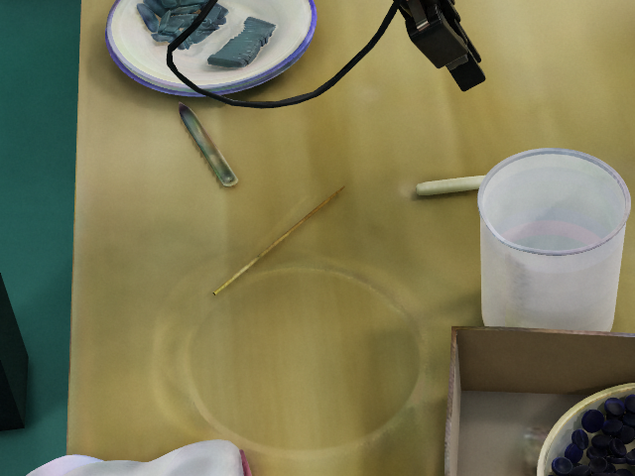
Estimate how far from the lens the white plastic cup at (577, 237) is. 1241 mm
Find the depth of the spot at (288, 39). 1501 mm
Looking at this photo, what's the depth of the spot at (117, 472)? 1140 mm
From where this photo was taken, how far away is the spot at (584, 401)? 1138 mm
